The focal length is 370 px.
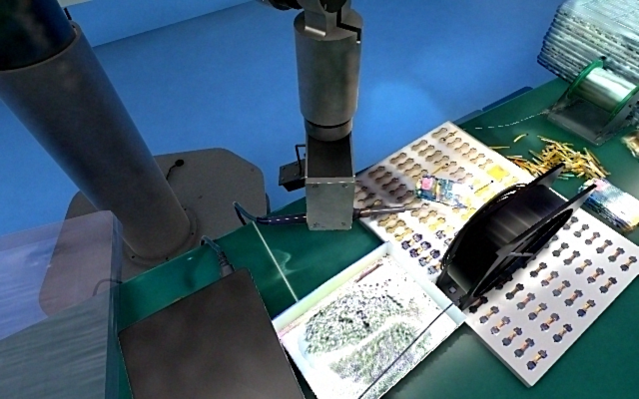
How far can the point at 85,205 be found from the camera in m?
1.08

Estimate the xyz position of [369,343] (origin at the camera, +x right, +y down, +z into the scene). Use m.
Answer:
(0.055, 0.156, 0.401)

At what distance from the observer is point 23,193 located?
161.7cm

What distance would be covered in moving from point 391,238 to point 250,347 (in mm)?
238

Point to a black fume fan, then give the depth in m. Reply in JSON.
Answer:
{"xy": [513, 230], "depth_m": 0.334}

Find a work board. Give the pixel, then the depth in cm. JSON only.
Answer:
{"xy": [493, 345], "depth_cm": 39.8}

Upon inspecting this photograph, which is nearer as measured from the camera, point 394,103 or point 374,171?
point 374,171

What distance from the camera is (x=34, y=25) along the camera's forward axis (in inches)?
20.12

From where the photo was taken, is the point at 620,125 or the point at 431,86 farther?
the point at 431,86

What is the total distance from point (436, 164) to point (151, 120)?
171.2cm

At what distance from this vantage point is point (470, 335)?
1.358 feet

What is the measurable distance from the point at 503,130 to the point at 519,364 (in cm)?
37.7

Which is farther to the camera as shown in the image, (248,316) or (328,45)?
(248,316)

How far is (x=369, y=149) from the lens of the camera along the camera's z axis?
1.70 meters

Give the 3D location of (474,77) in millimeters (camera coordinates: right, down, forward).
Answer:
(835, -658, 1994)

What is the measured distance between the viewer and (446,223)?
1.622 feet

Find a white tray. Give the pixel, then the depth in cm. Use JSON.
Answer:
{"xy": [381, 268], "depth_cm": 46.4}

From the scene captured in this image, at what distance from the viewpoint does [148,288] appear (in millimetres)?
464

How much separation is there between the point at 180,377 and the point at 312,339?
0.494 ft

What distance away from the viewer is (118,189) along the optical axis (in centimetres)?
74.1
